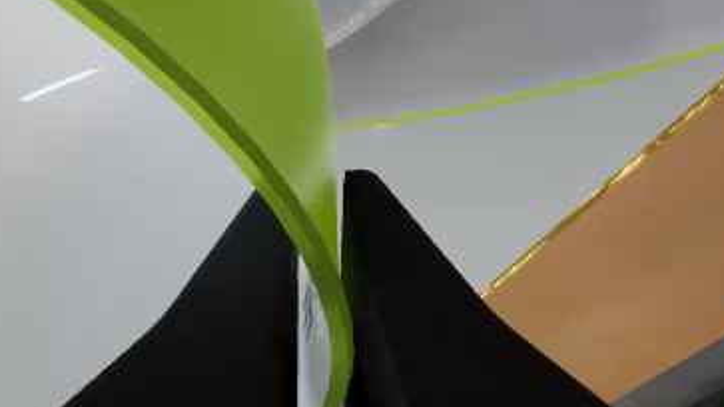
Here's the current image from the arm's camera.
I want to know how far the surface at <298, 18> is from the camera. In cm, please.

around 7.6 centimeters

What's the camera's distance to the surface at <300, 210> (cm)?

around 6.0 centimeters

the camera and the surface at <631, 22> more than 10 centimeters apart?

yes

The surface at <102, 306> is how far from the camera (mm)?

around 131 millimeters

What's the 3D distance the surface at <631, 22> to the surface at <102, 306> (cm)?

around 10.9 centimeters

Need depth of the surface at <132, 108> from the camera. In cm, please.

around 13.5 centimeters

